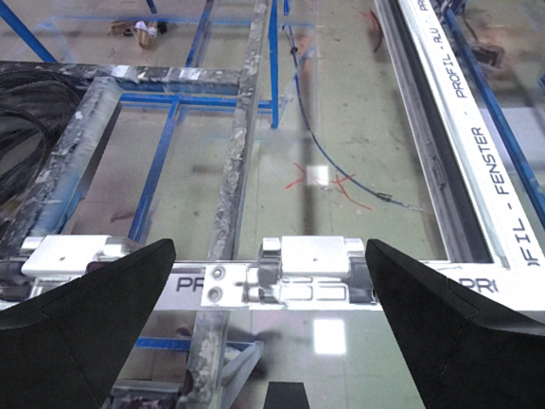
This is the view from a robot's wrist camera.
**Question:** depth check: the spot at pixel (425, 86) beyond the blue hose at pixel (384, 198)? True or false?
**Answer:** False.

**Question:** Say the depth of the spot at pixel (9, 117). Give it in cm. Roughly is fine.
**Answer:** 47 cm.

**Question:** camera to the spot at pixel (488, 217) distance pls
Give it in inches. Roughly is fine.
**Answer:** 12 in.

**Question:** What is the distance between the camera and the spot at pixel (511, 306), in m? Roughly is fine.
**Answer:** 0.25 m.

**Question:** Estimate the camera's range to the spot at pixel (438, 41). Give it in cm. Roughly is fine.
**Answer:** 45 cm.

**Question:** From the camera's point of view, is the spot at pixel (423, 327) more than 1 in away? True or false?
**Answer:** True.

